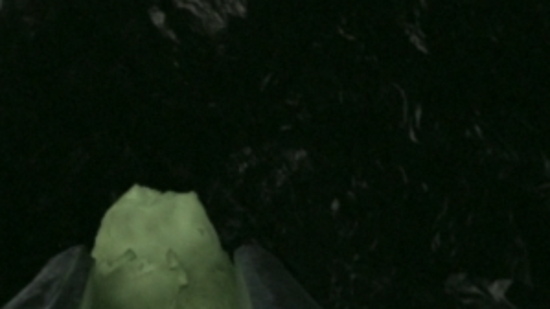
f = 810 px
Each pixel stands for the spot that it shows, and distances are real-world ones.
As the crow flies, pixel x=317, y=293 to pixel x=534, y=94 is 6.2 in.
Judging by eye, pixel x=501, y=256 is 8.2 in from the camera.
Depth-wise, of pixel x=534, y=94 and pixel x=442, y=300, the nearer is pixel x=534, y=94.
